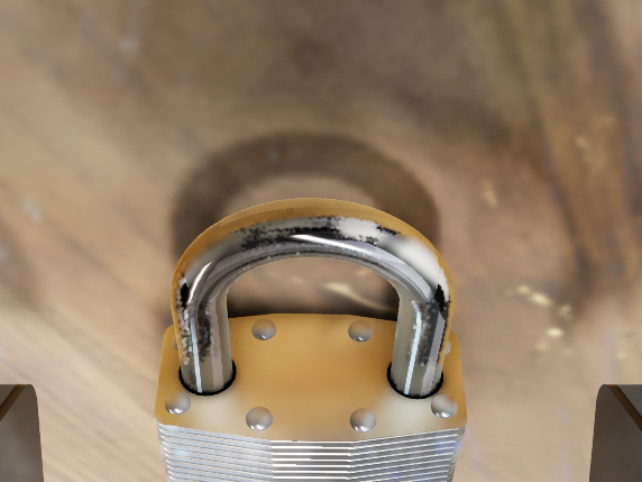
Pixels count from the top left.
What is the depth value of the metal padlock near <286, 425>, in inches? 5.8 in
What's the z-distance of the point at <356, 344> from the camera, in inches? 6.2 in
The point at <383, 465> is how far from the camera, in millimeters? 152 mm
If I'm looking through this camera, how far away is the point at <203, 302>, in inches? 5.2 in
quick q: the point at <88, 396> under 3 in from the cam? nope
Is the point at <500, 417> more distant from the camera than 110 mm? yep
